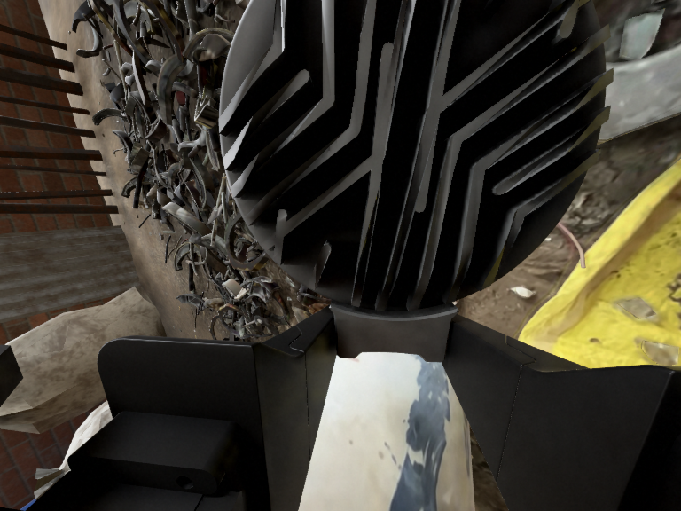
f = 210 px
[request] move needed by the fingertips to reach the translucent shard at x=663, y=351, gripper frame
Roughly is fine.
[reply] right 28 cm; down 8 cm; forward 11 cm
